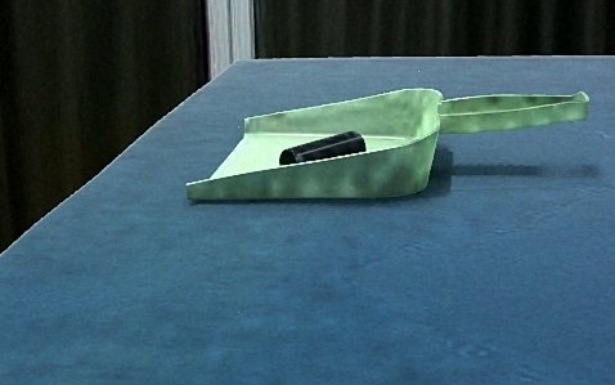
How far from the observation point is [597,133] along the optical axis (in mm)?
581

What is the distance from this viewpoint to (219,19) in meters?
1.03

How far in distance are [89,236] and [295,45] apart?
0.65 metres

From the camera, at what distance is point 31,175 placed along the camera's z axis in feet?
3.54

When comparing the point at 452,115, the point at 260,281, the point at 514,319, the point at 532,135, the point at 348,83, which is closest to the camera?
the point at 514,319

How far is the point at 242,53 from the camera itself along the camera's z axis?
105.2 centimetres

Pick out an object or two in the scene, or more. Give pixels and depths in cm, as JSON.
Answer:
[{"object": "light green dustpan", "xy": [399, 166], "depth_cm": 46.7}]

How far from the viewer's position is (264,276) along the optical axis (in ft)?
1.28

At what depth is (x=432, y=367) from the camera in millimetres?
317

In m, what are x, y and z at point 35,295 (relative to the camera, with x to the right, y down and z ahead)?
(-0.096, 0.036, 0.378)

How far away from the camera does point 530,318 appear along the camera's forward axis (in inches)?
13.73

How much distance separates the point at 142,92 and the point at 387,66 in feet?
1.14

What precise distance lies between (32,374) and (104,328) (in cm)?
3.5

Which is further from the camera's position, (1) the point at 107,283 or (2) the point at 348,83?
(2) the point at 348,83

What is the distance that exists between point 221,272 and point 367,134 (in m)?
0.20

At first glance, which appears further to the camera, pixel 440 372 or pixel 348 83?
pixel 348 83

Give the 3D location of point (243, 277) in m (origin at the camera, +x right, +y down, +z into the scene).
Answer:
(-0.023, 0.031, 0.389)

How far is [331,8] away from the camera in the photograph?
104.3 cm
